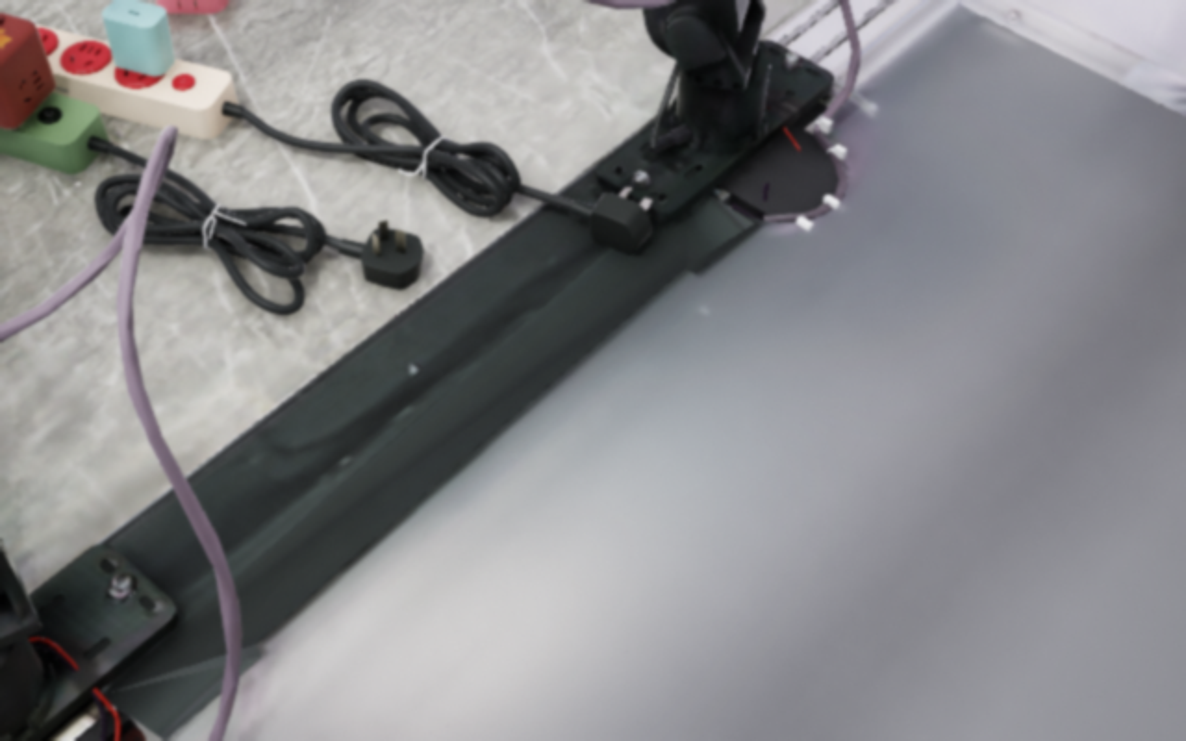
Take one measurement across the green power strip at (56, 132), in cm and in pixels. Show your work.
True size ≈ 5.4 cm
Edge pixels: (46, 168), (68, 96)
Size in pixels = sqrt((68 - 46)^2 + (168 - 96)^2) = 75 px
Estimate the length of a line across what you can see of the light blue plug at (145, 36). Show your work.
True size ≈ 4.4 cm
Edge pixels: (109, 43), (170, 32)
Size in pixels = sqrt((170 - 109)^2 + (43 - 32)^2) = 62 px
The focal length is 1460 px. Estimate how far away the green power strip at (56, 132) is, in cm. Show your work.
Depth = focal length * true size / size in pixels = 1460 * 5.4 / 75 = 105.1 cm
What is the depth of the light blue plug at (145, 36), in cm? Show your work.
Depth = focal length * true size / size in pixels = 1460 * 4.4 / 62 = 103.6 cm
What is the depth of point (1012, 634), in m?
0.806
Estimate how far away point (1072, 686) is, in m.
0.787
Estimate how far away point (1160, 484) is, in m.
0.873
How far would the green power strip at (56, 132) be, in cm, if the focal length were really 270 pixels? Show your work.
Depth = focal length * true size / size in pixels = 270 * 5.4 / 75 = 19.4 cm
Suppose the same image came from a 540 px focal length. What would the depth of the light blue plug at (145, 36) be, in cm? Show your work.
Depth = focal length * true size / size in pixels = 540 * 4.4 / 62 = 38.3 cm
